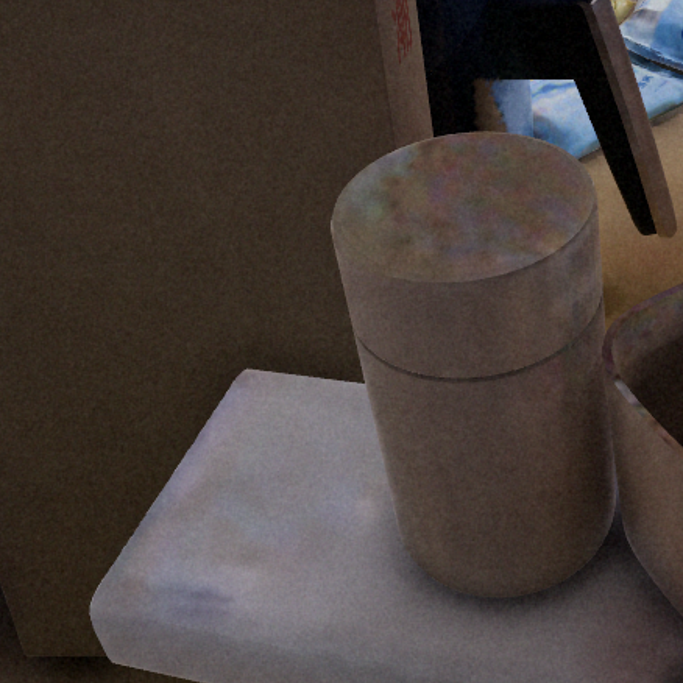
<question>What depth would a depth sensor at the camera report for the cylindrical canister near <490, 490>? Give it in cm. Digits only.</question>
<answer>19.3</answer>
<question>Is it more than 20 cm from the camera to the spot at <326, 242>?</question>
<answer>yes</answer>
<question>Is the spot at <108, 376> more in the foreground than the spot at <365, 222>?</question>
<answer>no</answer>
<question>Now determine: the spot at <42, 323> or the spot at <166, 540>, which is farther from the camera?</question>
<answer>spot at <42, 323></answer>
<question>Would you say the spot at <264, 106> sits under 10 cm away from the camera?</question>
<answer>no</answer>
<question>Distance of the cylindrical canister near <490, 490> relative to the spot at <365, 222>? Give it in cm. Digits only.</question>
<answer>5.3</answer>
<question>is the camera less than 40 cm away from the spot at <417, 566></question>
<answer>yes</answer>
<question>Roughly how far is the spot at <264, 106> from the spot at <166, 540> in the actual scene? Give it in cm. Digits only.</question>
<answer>10.5</answer>
